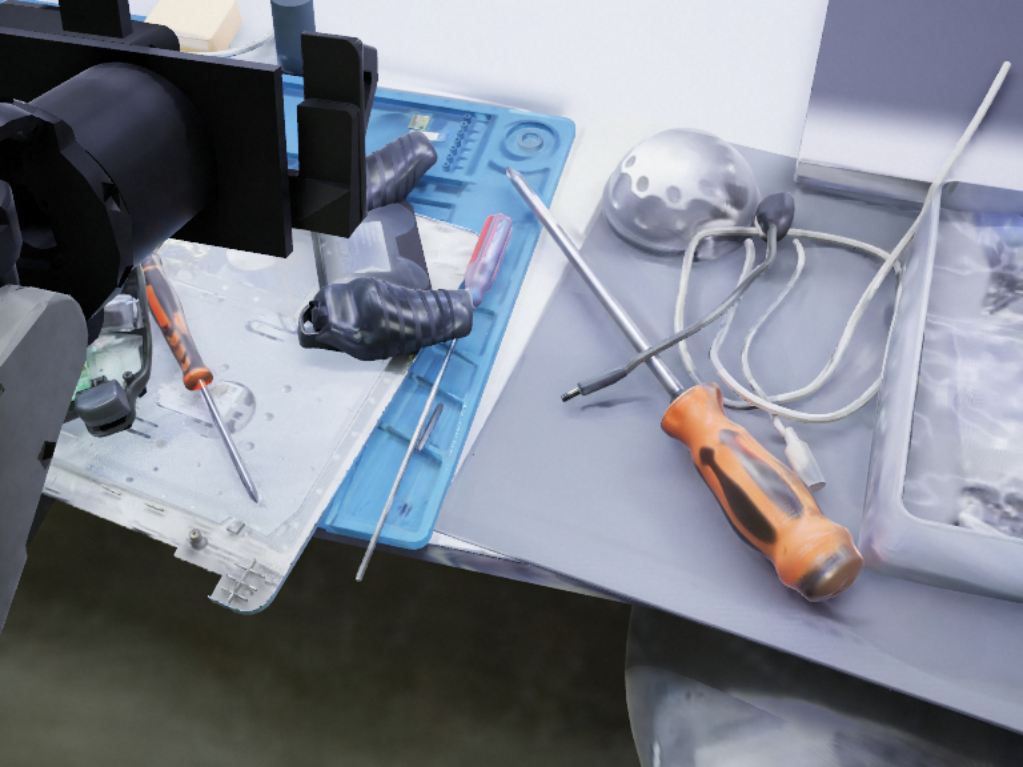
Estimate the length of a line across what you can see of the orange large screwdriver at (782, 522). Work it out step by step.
Actual size ≈ 11.6 cm
Opposite edges: (671, 398), (844, 591)
Size in pixels = sqrt((844 - 671)^2 + (591 - 398)^2) = 259 px
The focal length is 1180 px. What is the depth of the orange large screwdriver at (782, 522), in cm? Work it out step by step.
Distance = focal length * actual size / size in pixels = 1180 * 11.6 / 259 = 52.8 cm
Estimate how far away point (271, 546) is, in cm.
53.6
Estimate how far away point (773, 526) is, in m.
0.502
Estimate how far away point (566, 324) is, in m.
0.617
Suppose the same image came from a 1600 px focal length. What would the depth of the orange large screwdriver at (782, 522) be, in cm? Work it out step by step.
Distance = focal length * actual size / size in pixels = 1600 * 11.6 / 259 = 71.7 cm
